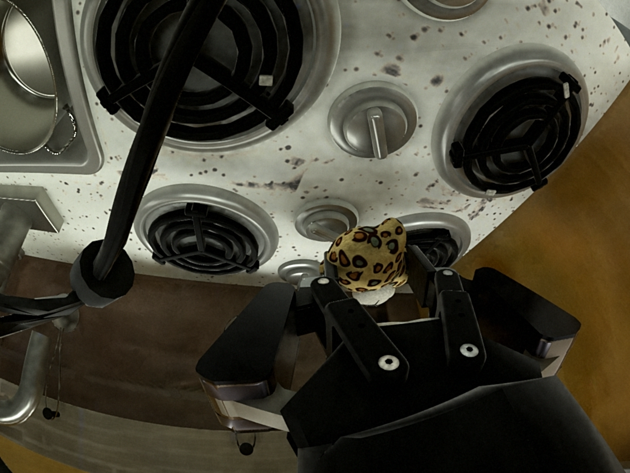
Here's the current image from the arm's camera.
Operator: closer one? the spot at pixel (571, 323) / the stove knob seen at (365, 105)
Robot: the spot at pixel (571, 323)
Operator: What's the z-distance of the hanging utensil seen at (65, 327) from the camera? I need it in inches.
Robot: 7.7 in
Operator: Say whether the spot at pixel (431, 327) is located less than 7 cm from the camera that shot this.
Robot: no
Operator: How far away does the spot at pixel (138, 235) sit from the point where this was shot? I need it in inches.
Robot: 8.6 in
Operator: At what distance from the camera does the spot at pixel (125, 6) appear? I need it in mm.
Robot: 77 mm
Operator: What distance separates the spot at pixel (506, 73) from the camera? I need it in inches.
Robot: 4.3 in
